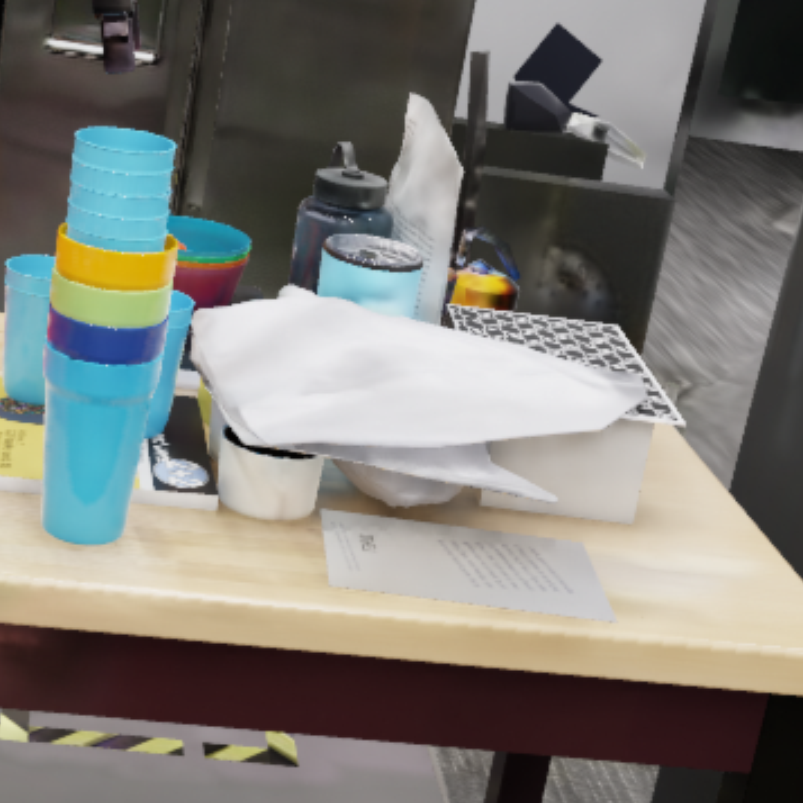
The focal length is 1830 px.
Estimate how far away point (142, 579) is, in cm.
132.0
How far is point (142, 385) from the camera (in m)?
1.324
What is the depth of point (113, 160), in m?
1.271
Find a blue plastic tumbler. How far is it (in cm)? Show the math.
Position in the image: (115, 414)
Edge pixels: (45, 438), (141, 450)
Size in pixels = sqrt((141 - 45)^2 + (450 - 438)^2) = 97 px
Actual size ≈ 7.1 cm
Depth = focal length * actual size / size in pixels = 1830 * 7.1 / 97 = 133.9 cm
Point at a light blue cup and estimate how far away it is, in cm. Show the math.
Position in the image: (140, 145)
Edge pixels: (74, 146), (172, 155)
Size in pixels = sqrt((172 - 74)^2 + (155 - 146)^2) = 98 px
Actual size ≈ 7.0 cm
Depth = focal length * actual size / size in pixels = 1830 * 7.0 / 98 = 130.7 cm
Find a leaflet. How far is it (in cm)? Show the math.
Position in the image: (412, 543)
Edge pixels: (324, 547), (600, 582)
Size in pixels = sqrt((600 - 324)^2 + (582 - 547)^2) = 278 px
Actual size ≈ 21.5 cm
Depth = focal length * actual size / size in pixels = 1830 * 21.5 / 278 = 141.5 cm
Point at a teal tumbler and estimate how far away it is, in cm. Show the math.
Position in the image: (379, 298)
Edge pixels: (319, 271), (418, 291)
Size in pixels = sqrt((418 - 319)^2 + (291 - 271)^2) = 101 px
Actual size ≈ 8.6 cm
Depth = focal length * actual size / size in pixels = 1830 * 8.6 / 101 = 155.8 cm
